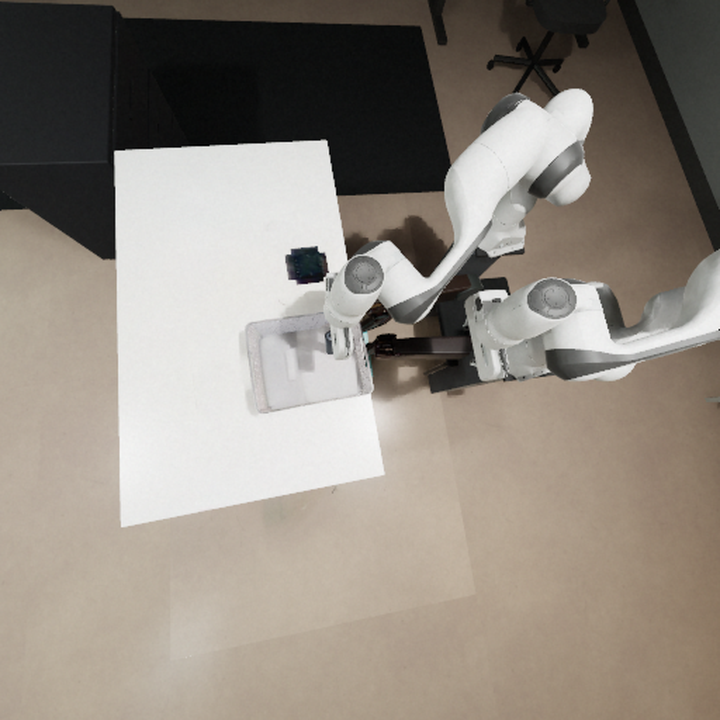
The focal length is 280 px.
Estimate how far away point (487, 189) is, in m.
0.498
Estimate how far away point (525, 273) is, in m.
2.014
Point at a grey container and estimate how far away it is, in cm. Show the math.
Pixel: (279, 346)
Edge pixels: (299, 315), (315, 403)
Span in pixels = sqrt((315 - 299)^2 + (403 - 315)^2) = 89 px
Physical span: about 29.7 cm
Distance = focal length * physical span / span in pixels = 280 * 29.7 / 89 = 93.4 cm
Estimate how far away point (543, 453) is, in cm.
177.6
